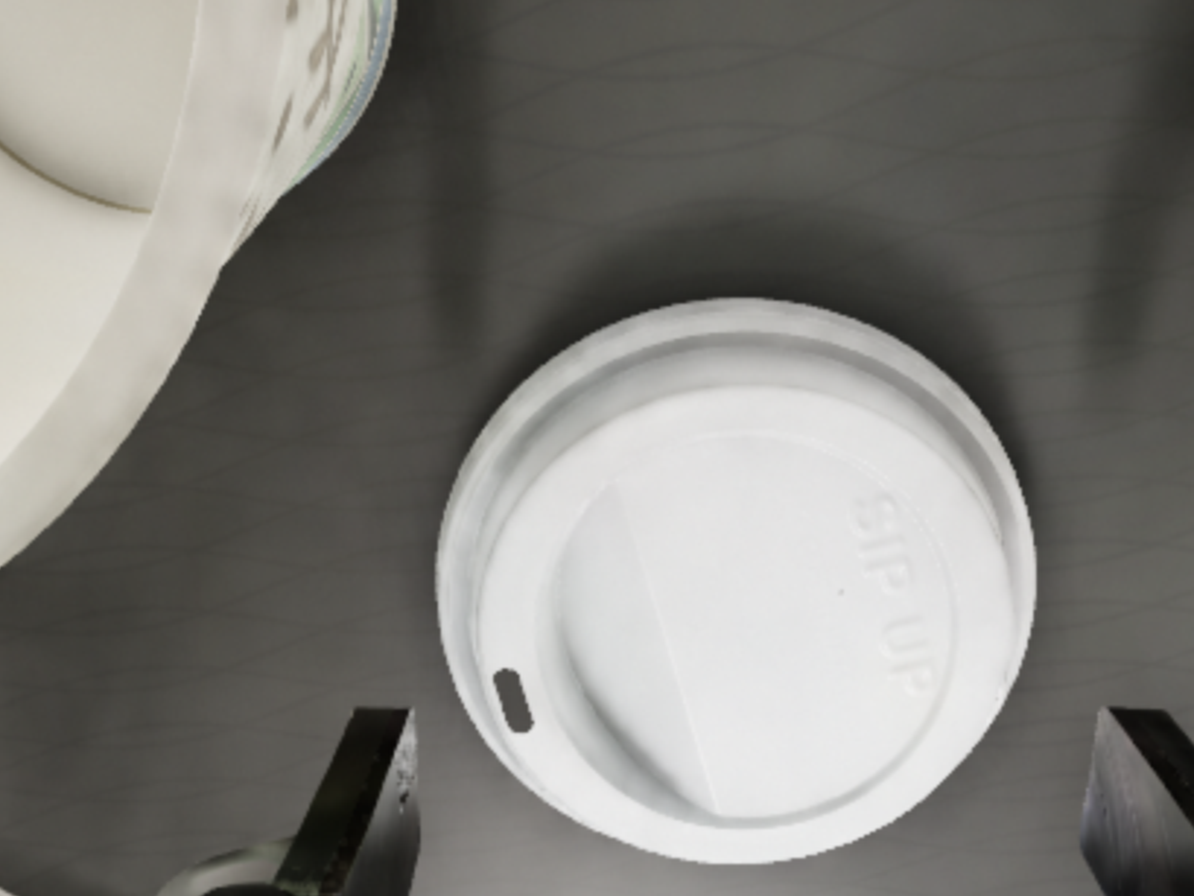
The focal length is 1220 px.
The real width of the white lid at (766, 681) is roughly 0.089 m.
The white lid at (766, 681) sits 0.176 m from the camera.
